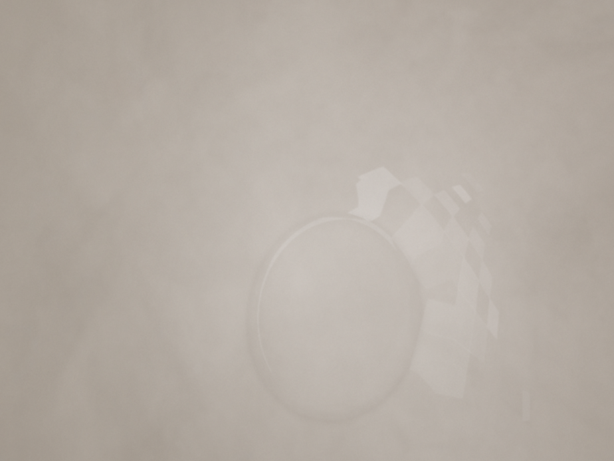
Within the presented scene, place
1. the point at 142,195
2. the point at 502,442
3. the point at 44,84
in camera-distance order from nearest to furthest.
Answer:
the point at 44,84 < the point at 142,195 < the point at 502,442

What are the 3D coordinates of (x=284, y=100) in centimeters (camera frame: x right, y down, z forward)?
(-0.4, -3.2, 6.6)

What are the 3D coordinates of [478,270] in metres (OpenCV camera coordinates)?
(0.068, 0.015, 0.094)

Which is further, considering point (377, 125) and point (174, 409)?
point (377, 125)

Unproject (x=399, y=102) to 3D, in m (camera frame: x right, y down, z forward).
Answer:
(0.029, -0.039, 0.077)

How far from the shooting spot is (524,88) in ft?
0.207

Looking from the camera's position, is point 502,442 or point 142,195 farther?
point 502,442

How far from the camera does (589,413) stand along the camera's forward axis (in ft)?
0.212

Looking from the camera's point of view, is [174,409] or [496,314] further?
[496,314]

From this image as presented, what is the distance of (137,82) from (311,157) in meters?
0.047

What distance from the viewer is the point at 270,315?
0.260ft

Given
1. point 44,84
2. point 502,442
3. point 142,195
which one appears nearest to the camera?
point 44,84

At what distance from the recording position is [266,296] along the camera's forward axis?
8.0cm

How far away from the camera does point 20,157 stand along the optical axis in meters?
0.032

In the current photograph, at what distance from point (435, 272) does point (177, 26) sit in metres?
0.100

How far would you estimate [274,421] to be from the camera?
0.071 metres

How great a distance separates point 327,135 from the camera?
79mm

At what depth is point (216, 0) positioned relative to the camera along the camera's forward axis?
41 mm

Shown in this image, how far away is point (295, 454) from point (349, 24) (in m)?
0.102

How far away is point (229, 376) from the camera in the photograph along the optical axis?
6.8 centimetres

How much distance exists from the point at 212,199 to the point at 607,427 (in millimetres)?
119

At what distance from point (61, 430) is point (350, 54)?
0.274 ft

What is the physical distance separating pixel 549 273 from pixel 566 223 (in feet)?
0.059
